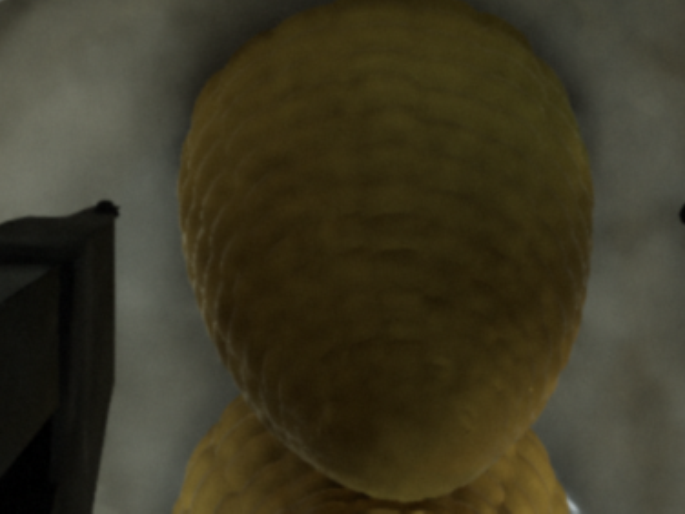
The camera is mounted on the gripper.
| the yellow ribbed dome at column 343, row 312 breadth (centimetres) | 3 |
